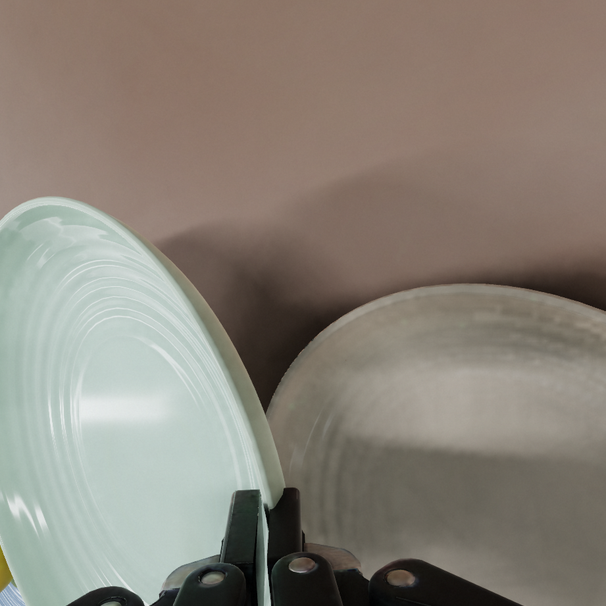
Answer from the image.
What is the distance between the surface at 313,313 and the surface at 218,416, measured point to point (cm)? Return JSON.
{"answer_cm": 7.1}

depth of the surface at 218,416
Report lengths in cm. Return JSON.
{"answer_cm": 19.5}

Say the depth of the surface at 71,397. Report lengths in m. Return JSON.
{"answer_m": 0.263}

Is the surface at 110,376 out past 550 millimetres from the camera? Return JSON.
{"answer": false}

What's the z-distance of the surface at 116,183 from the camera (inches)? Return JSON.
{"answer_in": 13.0}

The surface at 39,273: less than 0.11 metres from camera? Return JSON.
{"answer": false}

